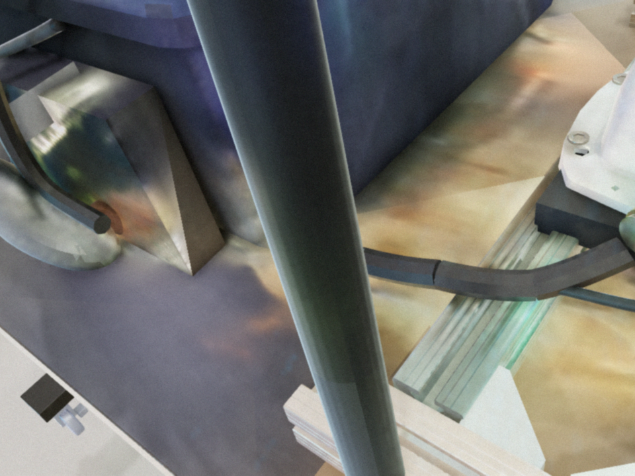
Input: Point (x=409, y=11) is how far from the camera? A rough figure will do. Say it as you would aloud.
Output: forty-one centimetres
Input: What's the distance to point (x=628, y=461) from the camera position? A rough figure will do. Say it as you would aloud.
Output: twenty-nine centimetres
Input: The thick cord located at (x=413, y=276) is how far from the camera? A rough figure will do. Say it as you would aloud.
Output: thirty-three centimetres
